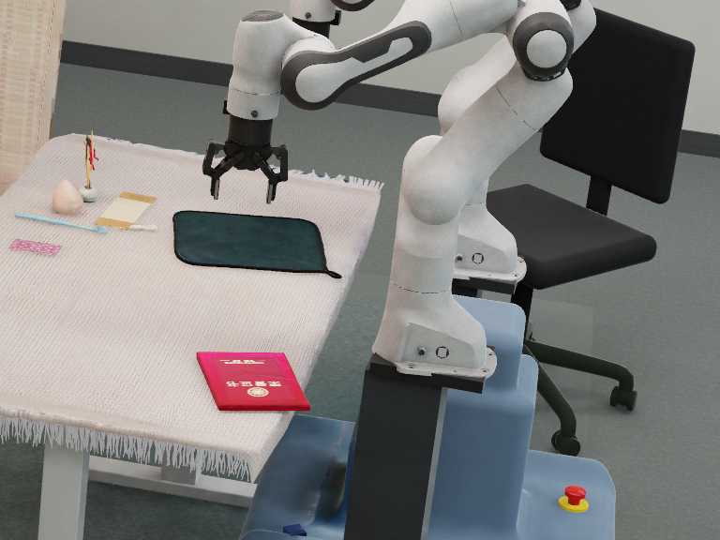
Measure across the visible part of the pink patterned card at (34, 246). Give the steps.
Actual span ≈ 9.3 cm
Edge pixels: (12, 243), (59, 250)
Span in pixels = √((59 − 12)² + (250 − 243)²) = 48 px
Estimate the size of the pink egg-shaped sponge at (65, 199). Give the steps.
Actual span ≈ 6.6 cm
Edge pixels: (55, 189), (78, 212)
Span in pixels = √((78 − 55)² + (212 − 189)²) = 33 px
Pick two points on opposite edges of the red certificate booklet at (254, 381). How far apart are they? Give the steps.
Actual span ≈ 16.1 cm
Edge pixels: (206, 381), (297, 381)
Span in pixels = 297 − 206 = 91 px
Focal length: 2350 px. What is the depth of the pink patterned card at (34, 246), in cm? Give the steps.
Depth = focal length × actual span / span in pixels = 2350 × 9.3 / 48 = 455.3 cm
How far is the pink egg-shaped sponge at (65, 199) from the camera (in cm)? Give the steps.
Depth = focal length × actual span / span in pixels = 2350 × 6.6 / 33 = 470.0 cm
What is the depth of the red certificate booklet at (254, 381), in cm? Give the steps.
Depth = focal length × actual span / span in pixels = 2350 × 16.1 / 91 = 415.8 cm
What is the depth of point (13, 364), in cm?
402.3
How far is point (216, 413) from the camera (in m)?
3.932
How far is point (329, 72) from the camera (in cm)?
388.1
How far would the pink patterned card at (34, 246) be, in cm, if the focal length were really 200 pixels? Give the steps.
Depth = focal length × actual span / span in pixels = 200 × 9.3 / 48 = 38.8 cm
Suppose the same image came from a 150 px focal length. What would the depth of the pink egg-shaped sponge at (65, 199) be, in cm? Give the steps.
Depth = focal length × actual span / span in pixels = 150 × 6.6 / 33 = 30.0 cm
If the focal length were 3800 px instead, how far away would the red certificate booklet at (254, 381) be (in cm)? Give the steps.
Depth = focal length × actual span / span in pixels = 3800 × 16.1 / 91 = 672.3 cm
